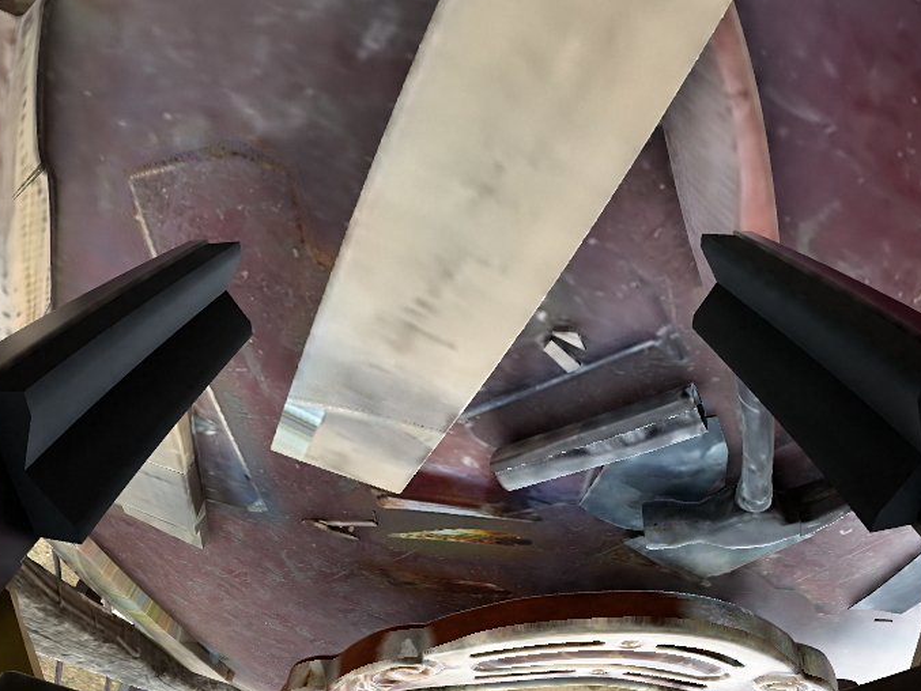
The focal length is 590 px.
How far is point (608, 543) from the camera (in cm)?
36.3
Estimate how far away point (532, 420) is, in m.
0.304
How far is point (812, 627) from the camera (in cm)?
40.6
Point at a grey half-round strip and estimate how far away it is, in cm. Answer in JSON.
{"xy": [663, 422], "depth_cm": 25.6}
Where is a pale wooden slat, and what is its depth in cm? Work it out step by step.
Pixel: (425, 252)
Edges: (391, 114), (598, 217)
Size in pixels = √((598 − 391)² + (217 − 114)²) = 231 px
Real size ≈ 6.9 cm
Distance from the camera = focal length × real size ÷ size in pixels = 590 × 6.9 ÷ 231 = 17.6 cm
